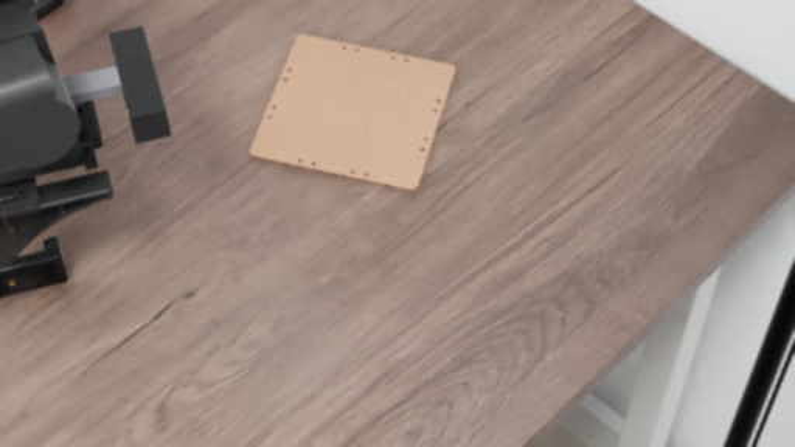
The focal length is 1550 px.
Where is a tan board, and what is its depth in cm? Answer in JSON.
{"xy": [356, 89], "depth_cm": 137.3}
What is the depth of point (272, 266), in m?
1.26
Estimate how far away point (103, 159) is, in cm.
132.4
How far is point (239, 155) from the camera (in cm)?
132.9
